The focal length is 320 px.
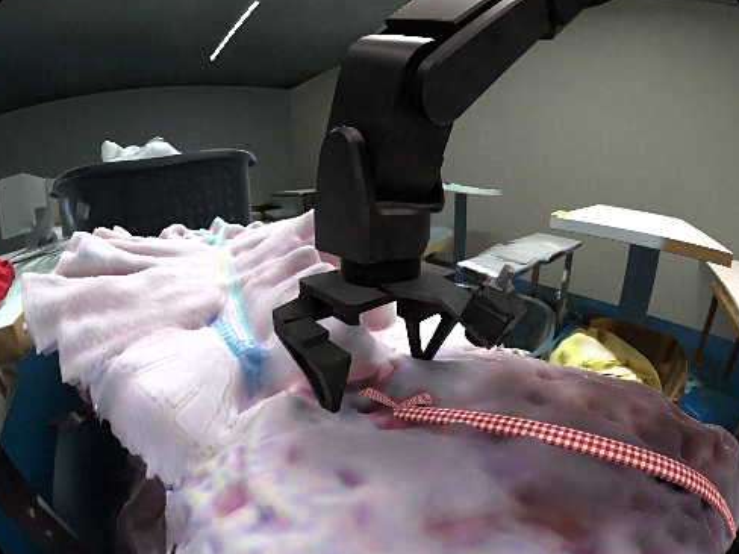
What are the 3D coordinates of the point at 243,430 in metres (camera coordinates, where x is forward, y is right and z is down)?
(0.194, -0.090, 0.109)

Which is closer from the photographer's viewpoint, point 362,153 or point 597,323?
point 362,153

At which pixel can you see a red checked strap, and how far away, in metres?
(555, 432), 0.131 metres

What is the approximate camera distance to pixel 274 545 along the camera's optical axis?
93mm

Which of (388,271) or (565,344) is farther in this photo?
(565,344)

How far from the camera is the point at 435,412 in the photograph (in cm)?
18.4

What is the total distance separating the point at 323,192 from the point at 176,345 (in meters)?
0.165

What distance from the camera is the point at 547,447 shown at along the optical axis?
0.415 feet

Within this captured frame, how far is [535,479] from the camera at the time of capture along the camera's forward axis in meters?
0.109

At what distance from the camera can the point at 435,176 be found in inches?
7.94

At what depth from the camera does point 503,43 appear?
0.146 m

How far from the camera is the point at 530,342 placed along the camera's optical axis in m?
0.883

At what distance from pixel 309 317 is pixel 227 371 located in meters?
0.091

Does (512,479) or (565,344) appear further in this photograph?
(565,344)

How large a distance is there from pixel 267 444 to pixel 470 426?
0.117m

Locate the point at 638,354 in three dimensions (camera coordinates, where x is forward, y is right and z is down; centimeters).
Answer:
(61.5, 71.9, 21.0)

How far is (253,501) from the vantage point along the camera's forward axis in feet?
0.388

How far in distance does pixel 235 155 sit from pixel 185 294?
345 millimetres
